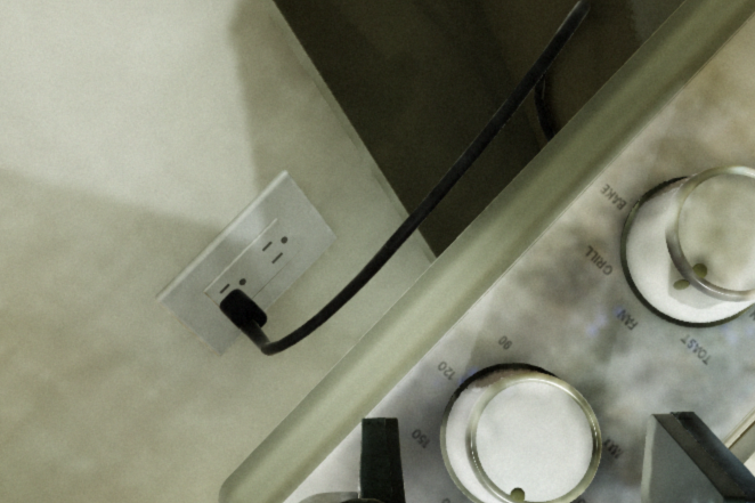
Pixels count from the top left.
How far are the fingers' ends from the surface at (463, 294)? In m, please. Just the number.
0.054
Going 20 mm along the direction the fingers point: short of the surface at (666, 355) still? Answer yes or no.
yes
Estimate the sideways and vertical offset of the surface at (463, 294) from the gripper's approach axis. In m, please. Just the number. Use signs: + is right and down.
(-0.006, -0.020)
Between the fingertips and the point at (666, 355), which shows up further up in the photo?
the point at (666, 355)
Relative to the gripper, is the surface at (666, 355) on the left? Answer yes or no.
no
